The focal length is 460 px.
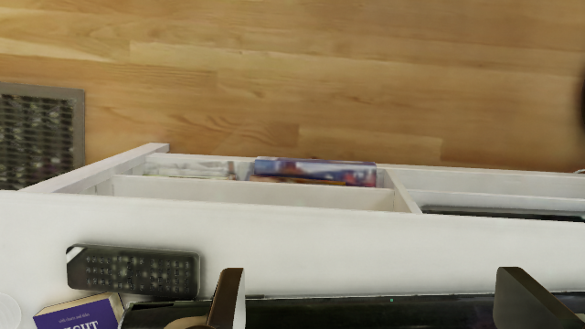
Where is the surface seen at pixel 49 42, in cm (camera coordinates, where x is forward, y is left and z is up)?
(116.1, 61.8, 31.1)

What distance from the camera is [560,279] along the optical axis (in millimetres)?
527

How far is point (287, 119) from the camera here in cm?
114.6

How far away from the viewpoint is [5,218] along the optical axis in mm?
568

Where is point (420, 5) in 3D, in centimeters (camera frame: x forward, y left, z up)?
(107.0, -30.1, 37.2)

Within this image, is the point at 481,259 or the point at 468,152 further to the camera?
the point at 468,152

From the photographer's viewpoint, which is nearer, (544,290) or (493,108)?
(544,290)

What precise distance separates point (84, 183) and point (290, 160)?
401 millimetres

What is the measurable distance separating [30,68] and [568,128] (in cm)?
135.0

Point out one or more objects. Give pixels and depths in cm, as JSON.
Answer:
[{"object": "magazines", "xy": [207, 173], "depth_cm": 100.8}, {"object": "black remote control", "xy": [148, 272], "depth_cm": 54.1}]

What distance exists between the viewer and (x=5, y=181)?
1.24m

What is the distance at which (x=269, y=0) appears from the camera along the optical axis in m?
1.10

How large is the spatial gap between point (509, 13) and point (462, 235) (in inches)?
29.52

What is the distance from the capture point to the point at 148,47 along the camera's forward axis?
1.14 meters

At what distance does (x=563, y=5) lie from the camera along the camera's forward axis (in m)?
1.04

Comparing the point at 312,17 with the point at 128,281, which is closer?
the point at 128,281

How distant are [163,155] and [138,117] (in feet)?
0.63

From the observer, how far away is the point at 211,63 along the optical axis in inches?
44.74
